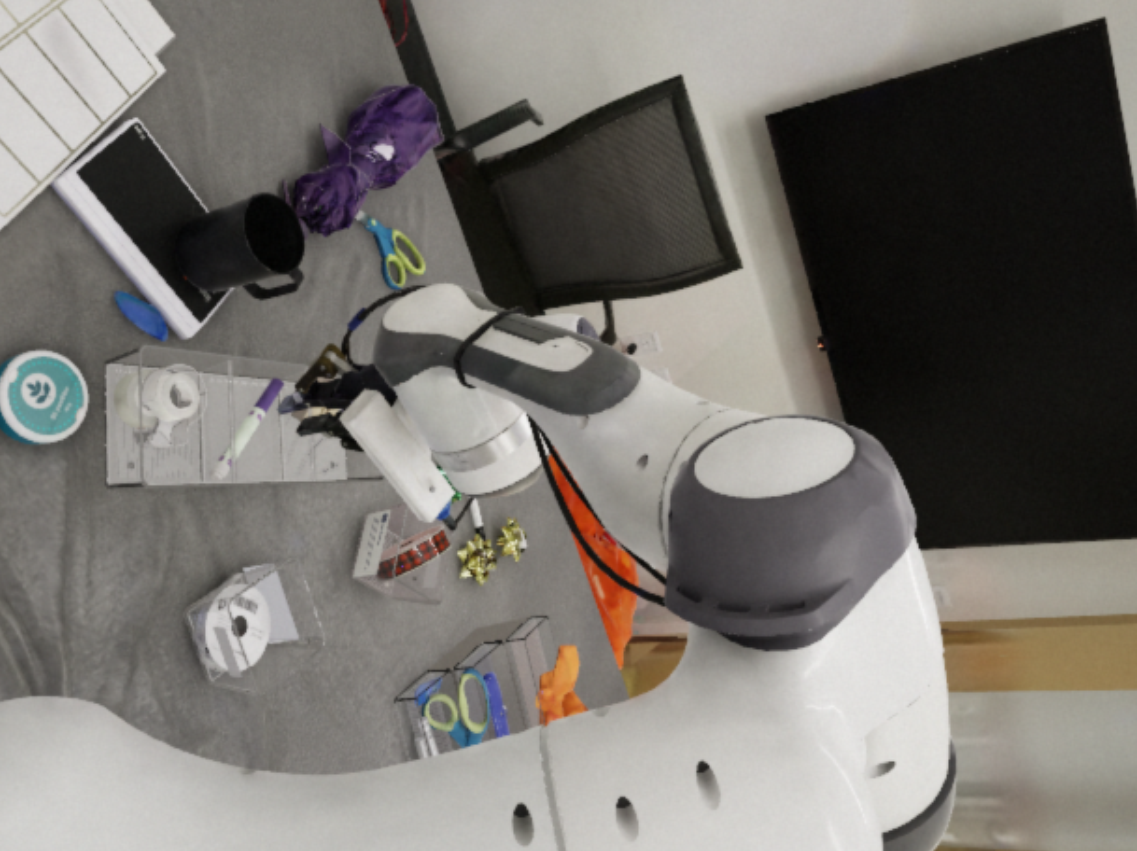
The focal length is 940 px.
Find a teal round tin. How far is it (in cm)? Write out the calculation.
Position in the image: (28, 409)
Edge pixels: (37, 351), (37, 444)
Apparent span = 444 - 351 = 93 px
Real span ≈ 7.8 cm
Depth = focal length * real span / apparent span = 940 * 7.8 / 93 = 78.8 cm
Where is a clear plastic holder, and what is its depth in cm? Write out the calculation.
Position in the image: (284, 648)
Edge pixels: (238, 578), (277, 686)
Apparent span = sqrt((277 - 238)^2 + (686 - 578)^2) = 115 px
Real span ≈ 10.9 cm
Depth = focal length * real span / apparent span = 940 * 10.9 / 115 = 89.1 cm
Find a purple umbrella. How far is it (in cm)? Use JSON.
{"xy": [378, 140], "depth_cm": 122.3}
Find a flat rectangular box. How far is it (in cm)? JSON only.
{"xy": [109, 189], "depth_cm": 88.5}
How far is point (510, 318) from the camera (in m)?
0.67
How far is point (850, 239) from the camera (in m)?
2.31
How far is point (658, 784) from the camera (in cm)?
31.9
